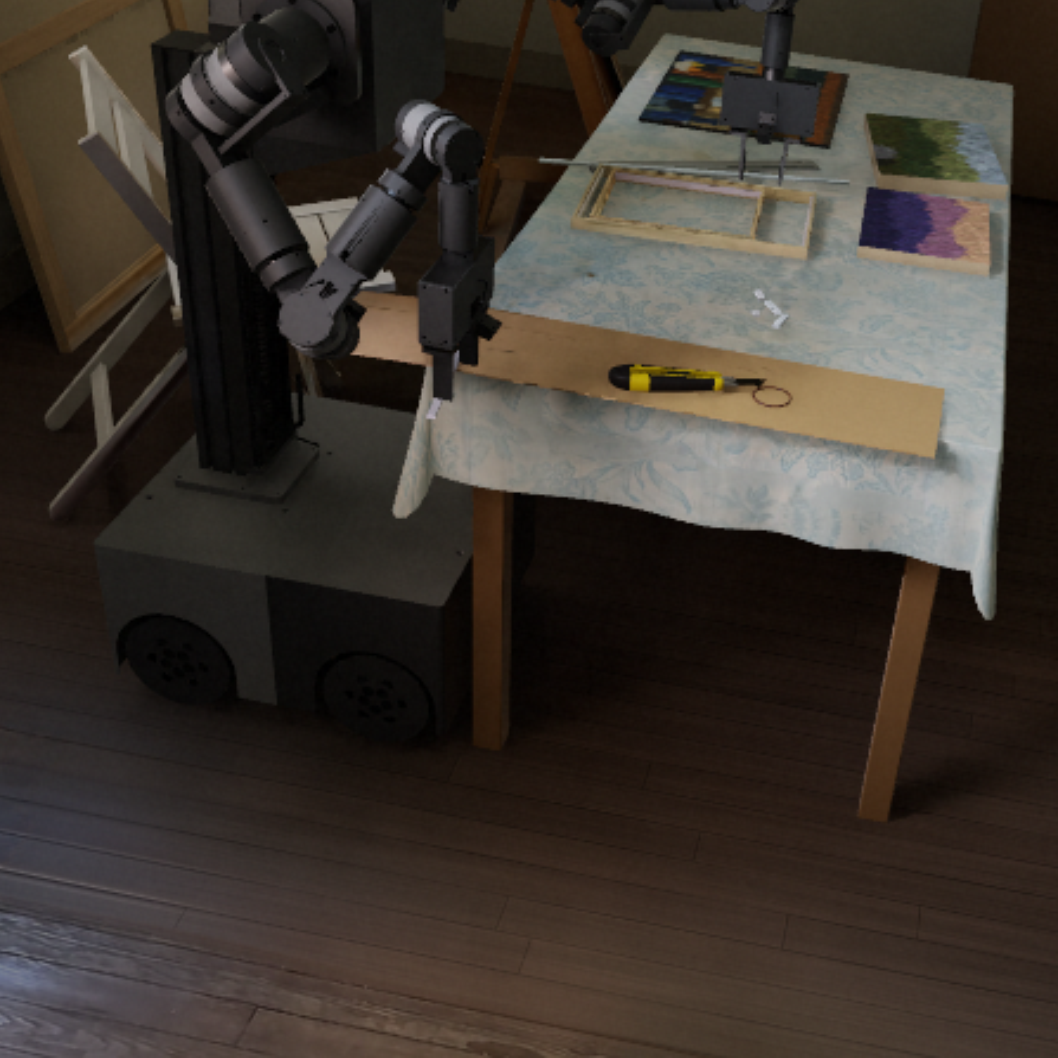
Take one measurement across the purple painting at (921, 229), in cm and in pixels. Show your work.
Real size ≈ 21.9 cm
Edge pixels: (861, 221), (989, 240)
Apparent size = √((989 − 861)² + (240 − 221)²) = 129 px
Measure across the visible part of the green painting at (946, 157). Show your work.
Real size ≈ 24.9 cm
Edge pixels: (868, 150), (998, 162)
Apparent size = √((998 − 868)² + (162 − 150)²) = 131 px
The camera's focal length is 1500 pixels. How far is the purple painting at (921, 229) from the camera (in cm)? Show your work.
Depth = focal length × real size / apparent size = 1500 × 21.9 / 129 = 254.7 cm
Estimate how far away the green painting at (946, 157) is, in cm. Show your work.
Depth = focal length × real size / apparent size = 1500 × 24.9 / 131 = 285.1 cm
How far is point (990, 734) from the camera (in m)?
2.70
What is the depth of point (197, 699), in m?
2.51
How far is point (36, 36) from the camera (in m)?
3.34
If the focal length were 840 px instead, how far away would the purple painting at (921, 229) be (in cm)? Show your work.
Depth = focal length × real size / apparent size = 840 × 21.9 / 129 = 142.6 cm
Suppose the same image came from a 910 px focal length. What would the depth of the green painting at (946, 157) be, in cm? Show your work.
Depth = focal length × real size / apparent size = 910 × 24.9 / 131 = 173.0 cm
